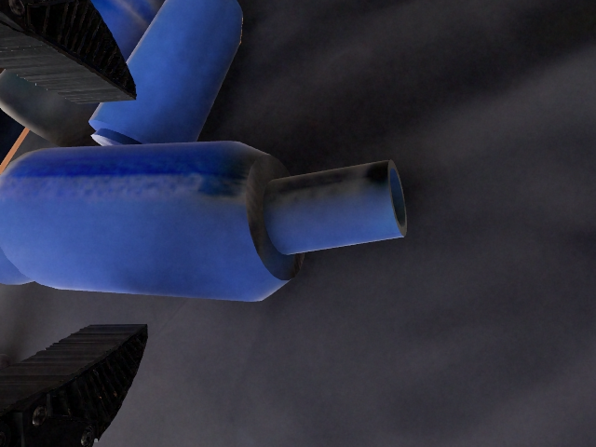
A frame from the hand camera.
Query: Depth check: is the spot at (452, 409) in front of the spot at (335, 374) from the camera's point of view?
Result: Yes
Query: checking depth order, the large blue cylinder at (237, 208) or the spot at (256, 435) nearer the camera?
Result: large blue cylinder at (237, 208)
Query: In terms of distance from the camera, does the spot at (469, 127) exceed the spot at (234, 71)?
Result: No
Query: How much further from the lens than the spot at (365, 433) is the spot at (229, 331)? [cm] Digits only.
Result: 4.4
